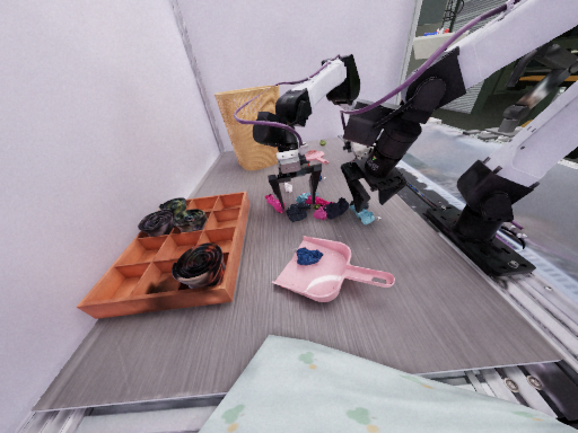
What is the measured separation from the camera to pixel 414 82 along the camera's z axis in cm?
26.3

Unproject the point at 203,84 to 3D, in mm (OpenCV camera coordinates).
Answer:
(-441, -686, 957)

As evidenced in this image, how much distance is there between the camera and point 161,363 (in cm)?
28.6

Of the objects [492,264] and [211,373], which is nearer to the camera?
[211,373]

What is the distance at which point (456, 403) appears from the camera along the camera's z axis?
18.4cm

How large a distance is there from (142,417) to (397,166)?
90.7 centimetres

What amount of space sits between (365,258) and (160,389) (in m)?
0.402

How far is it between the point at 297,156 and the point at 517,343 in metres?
0.450

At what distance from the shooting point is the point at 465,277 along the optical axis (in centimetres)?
34.2

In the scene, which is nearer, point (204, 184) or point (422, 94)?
point (422, 94)

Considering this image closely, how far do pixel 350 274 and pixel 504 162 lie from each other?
0.304 m

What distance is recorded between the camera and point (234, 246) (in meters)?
0.405

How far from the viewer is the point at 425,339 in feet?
0.898

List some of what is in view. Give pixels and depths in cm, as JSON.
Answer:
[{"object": "dark green rolled cloth", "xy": [196, 215], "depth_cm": 50.1}, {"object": "dark paper scrap", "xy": [295, 210], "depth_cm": 55.1}, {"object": "pink dustpan", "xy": [317, 284], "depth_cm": 35.9}, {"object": "dark gray rolled cloth", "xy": [159, 228], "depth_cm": 46.0}]

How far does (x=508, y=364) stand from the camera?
24.5 centimetres

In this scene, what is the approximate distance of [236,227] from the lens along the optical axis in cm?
45.6

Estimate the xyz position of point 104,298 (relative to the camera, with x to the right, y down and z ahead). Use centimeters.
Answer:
(-36.8, 16.3, 36.9)

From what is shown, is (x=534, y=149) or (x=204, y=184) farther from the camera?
(x=204, y=184)
